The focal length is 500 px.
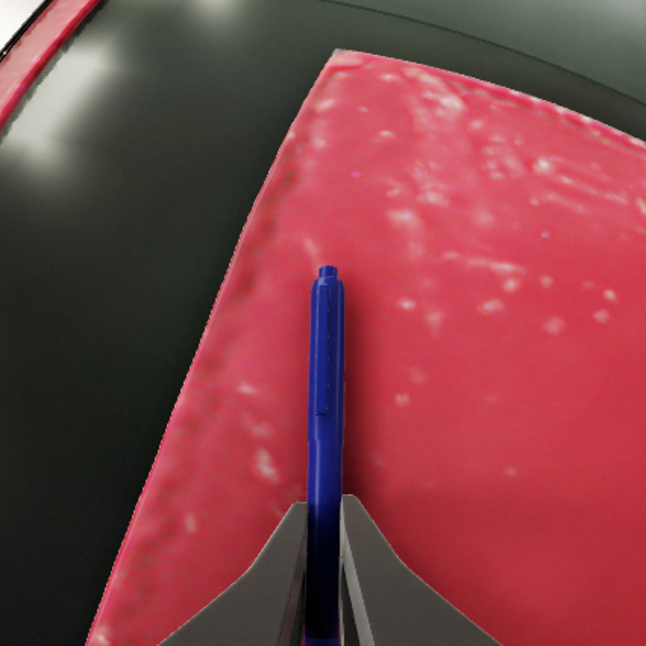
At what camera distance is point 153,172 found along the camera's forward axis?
157mm

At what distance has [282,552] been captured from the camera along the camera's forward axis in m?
0.079

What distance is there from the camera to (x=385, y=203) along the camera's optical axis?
139mm

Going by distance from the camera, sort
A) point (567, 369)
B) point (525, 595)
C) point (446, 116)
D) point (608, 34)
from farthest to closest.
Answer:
point (608, 34), point (446, 116), point (567, 369), point (525, 595)

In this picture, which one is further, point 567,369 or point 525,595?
point 567,369

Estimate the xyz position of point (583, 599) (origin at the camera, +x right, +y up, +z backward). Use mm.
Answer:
(67, -72, -104)

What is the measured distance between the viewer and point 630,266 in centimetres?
13.6

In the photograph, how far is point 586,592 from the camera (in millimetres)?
105

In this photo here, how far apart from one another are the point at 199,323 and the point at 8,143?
0.117 m

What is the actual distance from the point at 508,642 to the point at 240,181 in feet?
0.510

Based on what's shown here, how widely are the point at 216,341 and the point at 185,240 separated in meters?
0.042

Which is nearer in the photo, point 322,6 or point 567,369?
point 567,369

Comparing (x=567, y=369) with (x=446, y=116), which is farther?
(x=446, y=116)

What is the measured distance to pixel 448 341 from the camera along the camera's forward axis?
0.127 meters

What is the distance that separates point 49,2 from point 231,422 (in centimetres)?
22.8

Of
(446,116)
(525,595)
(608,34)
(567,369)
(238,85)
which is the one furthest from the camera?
(608,34)

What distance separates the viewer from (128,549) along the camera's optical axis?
0.107 m

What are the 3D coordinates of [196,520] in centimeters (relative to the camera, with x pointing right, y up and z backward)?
(-3.0, -4.7, -11.0)

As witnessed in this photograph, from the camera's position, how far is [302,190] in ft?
0.455

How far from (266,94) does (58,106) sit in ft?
0.282

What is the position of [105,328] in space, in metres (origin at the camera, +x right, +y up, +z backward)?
(-0.064, -0.002, -0.138)

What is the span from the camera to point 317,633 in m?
0.094

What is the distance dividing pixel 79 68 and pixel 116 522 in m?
0.178
